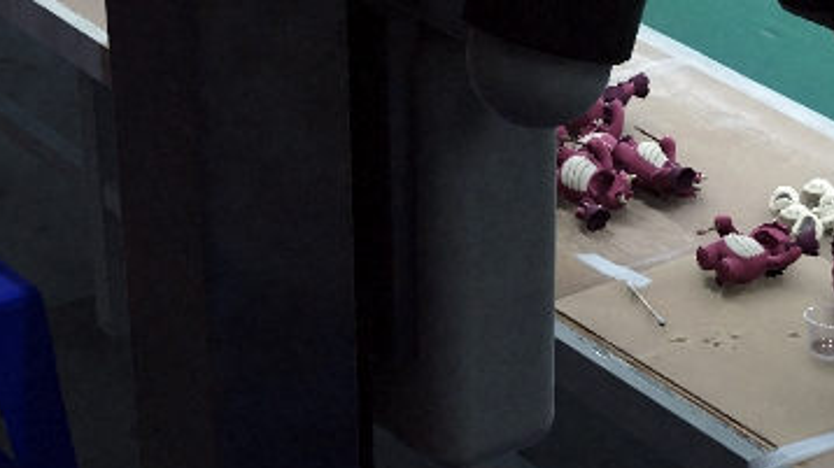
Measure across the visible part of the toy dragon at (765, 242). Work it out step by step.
True span ≈ 9.3 cm
Opposite edges: (696, 255), (815, 234)
Span in pixels = sqrt((815 - 696)^2 + (255 - 234)^2) = 121 px
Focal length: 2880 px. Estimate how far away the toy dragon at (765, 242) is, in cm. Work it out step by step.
Depth = focal length * true span / span in pixels = 2880 * 9.3 / 121 = 221.4 cm
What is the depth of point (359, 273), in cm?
168.9
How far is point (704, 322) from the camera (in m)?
2.18
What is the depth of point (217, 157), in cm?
157.7
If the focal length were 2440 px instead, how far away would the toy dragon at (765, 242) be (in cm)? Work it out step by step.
Depth = focal length * true span / span in pixels = 2440 * 9.3 / 121 = 187.5 cm
